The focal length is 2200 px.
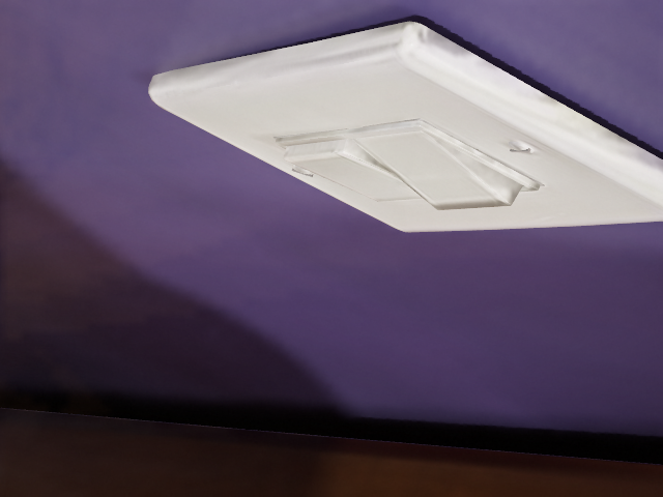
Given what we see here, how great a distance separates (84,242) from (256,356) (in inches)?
4.49

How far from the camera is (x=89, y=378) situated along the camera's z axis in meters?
1.053

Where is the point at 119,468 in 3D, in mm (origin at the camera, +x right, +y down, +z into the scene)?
(-98, 102, 1016)

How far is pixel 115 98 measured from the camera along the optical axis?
559mm

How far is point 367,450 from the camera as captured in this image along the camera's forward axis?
83.2cm

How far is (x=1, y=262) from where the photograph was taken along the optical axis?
0.840m

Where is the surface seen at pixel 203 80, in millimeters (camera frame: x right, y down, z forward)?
(-29, -38, 498)

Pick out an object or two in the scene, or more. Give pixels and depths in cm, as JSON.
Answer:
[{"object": "light switch", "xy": [328, 105], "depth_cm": 46.7}]

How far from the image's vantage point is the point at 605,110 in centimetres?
43.7

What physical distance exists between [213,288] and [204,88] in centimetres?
25.0

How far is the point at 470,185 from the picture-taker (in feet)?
1.534

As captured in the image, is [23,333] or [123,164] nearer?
[123,164]

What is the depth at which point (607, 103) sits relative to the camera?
0.433 meters

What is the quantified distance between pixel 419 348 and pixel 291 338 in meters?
0.074

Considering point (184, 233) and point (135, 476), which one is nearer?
point (184, 233)

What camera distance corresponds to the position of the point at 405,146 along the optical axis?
18.42 inches

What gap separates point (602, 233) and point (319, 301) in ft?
0.648

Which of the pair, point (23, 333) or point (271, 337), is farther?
point (23, 333)
